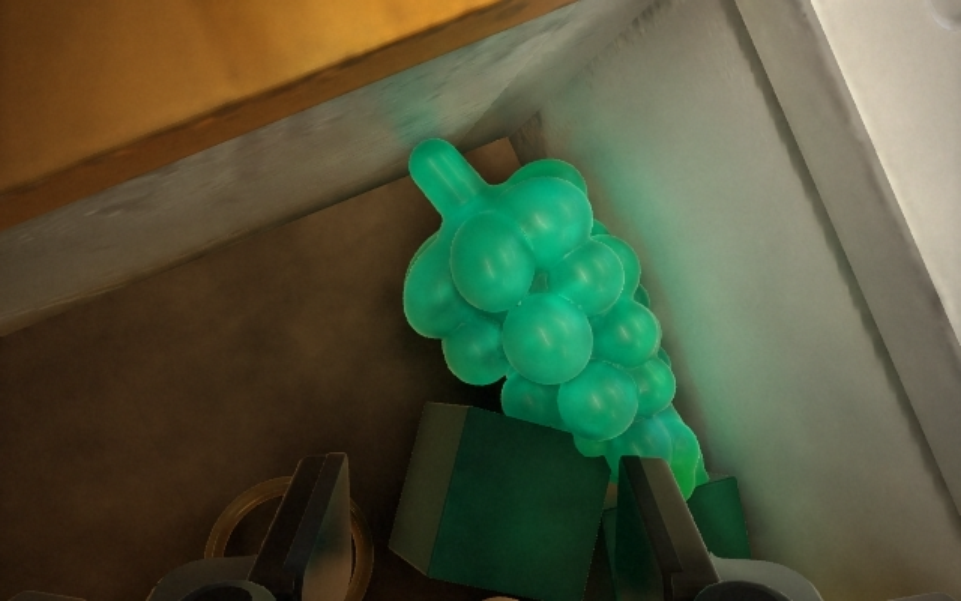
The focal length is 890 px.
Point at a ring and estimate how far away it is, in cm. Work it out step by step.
Pixel: (277, 486)
Opposite edges: (204, 553), (277, 477)
Apparent size = √((277 - 204)² + (553 - 477)²) = 105 px
True size ≈ 1.8 cm
Depth = focal length × true size / apparent size = 890 × 1.8 / 105 = 15.3 cm
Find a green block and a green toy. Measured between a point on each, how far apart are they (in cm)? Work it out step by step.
Green block: pixel (478, 528), depth ≈ 15.1 cm
Green toy: pixel (517, 296), depth ≈ 14.4 cm
Gap in the image plane ≈ 4.0 cm
Depth gap = 15.1 - 14.4 = 0.7 cm
Straight-line distance = √(gap in the image plane² + depth gap²) = √(4.0² + 0.7²) = 4.1 cm
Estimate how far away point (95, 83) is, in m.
0.08
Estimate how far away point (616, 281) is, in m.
0.15
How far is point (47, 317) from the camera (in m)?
0.16
